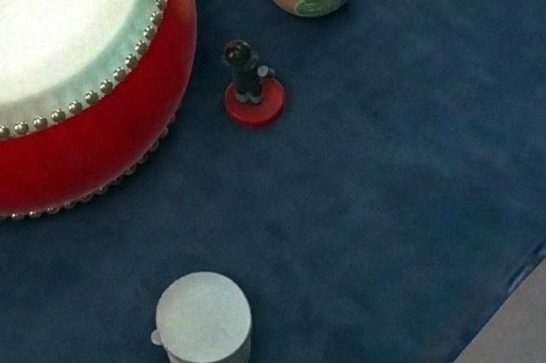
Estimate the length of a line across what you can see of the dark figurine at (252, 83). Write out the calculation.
Physical size ~ 3.2 cm
Edge pixels: (229, 85), (277, 81)
Apparent size = sqrt((277 - 229)**2 + (85 - 81)**2) = 48 px
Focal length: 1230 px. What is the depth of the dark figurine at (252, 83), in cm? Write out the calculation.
Depth = focal length * physical size / apparent size = 1230 * 3.2 / 48 = 82.0 cm
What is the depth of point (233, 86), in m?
0.822
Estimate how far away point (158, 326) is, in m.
0.712
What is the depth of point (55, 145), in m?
0.708
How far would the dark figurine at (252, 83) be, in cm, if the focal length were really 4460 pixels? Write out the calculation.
Depth = focal length * physical size / apparent size = 4460 * 3.2 / 48 = 297.3 cm
